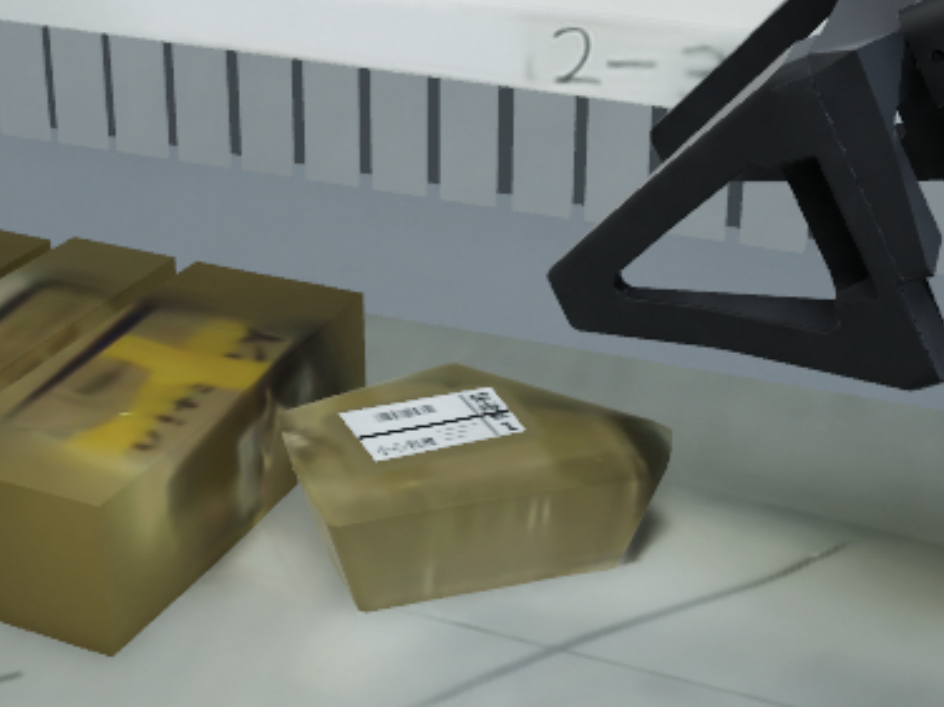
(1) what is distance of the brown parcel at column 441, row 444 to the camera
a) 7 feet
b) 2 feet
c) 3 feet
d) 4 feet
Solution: d
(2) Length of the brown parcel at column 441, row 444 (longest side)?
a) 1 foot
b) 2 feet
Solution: a
